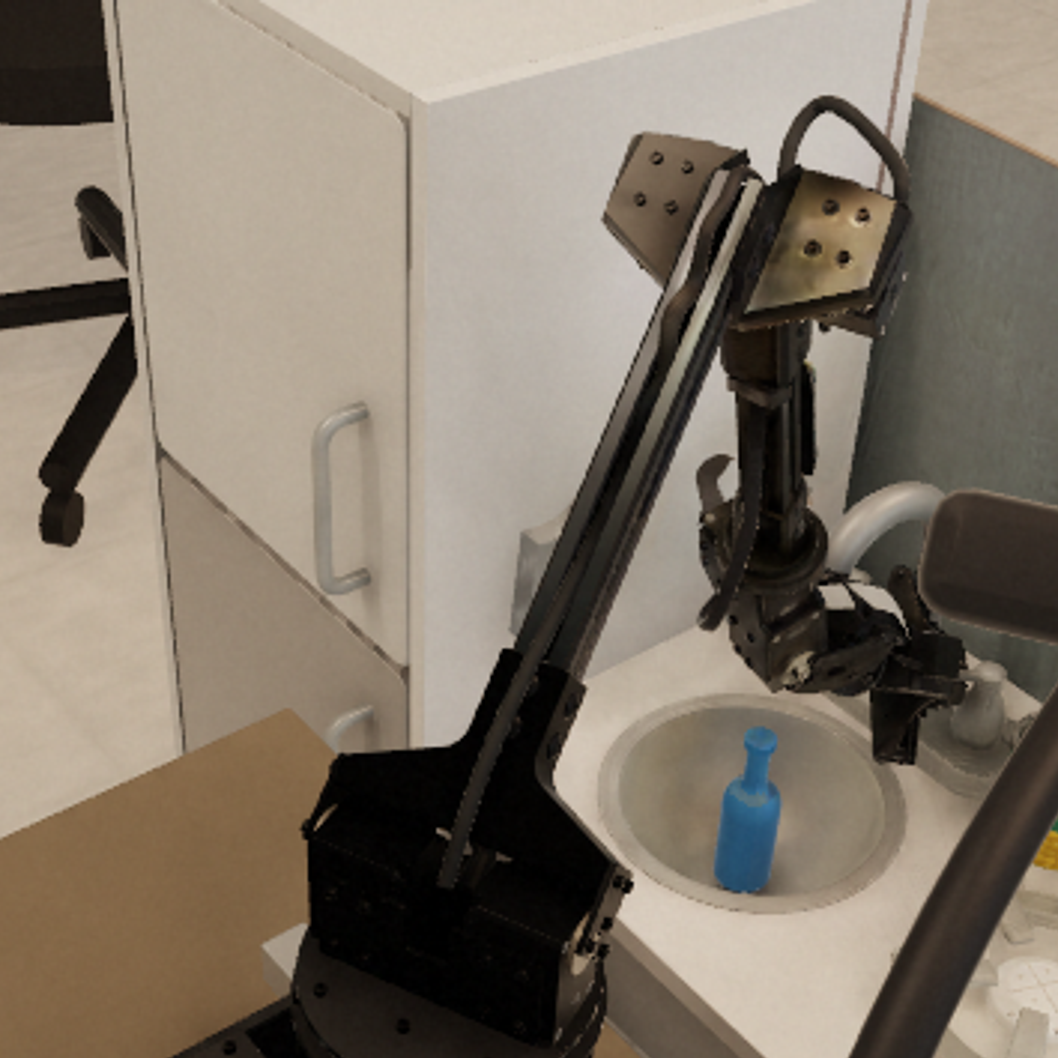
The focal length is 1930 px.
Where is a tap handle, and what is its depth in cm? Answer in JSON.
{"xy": [981, 718], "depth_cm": 102.8}
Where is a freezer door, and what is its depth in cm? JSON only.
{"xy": [270, 240], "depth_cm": 95.4}
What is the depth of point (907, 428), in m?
1.110
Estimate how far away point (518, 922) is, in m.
0.586
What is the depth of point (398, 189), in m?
0.845
